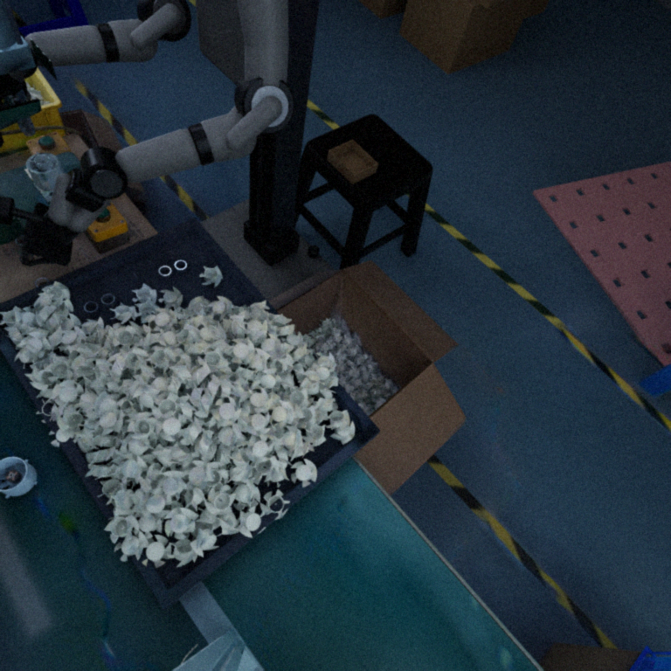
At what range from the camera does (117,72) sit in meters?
2.35

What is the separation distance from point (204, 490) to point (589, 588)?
1372mm

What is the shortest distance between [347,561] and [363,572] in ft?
0.10

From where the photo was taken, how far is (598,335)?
78.96 inches

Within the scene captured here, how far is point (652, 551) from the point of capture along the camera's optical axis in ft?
5.28

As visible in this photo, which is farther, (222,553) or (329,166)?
(329,166)

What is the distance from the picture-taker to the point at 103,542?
740mm

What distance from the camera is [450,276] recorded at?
204.2cm

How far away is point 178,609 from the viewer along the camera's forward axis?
71.3 cm

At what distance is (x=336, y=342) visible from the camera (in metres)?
1.68

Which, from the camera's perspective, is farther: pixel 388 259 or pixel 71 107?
pixel 71 107

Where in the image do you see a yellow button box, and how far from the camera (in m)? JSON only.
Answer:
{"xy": [115, 237], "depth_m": 0.960}

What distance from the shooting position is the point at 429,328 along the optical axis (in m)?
1.51

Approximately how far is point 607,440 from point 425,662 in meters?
1.37

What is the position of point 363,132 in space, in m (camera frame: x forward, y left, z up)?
(1.710, -0.096, 0.709)

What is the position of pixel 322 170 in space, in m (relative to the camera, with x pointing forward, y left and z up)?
(1.639, 0.042, 0.552)

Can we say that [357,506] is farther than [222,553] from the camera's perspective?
Yes

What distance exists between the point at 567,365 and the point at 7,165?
188.5 cm
